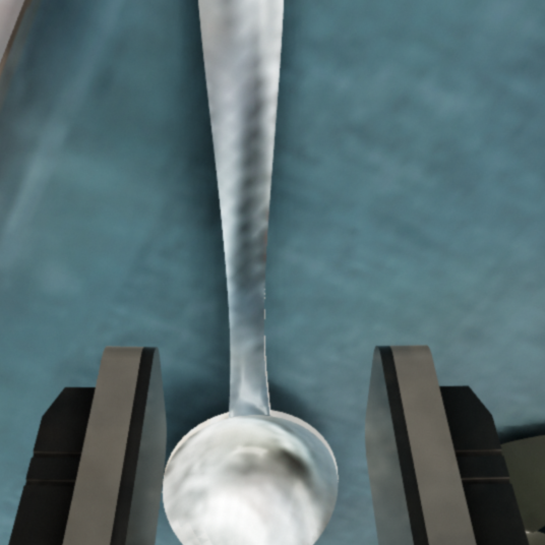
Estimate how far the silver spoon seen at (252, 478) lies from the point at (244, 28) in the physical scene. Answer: ~11.3cm.
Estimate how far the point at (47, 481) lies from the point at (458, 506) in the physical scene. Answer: ~4.7cm.
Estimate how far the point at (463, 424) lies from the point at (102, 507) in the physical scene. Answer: ~4.5cm.
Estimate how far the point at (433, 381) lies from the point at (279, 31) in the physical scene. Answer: ~5.7cm.
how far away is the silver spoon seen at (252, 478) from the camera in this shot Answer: ~20.6cm.
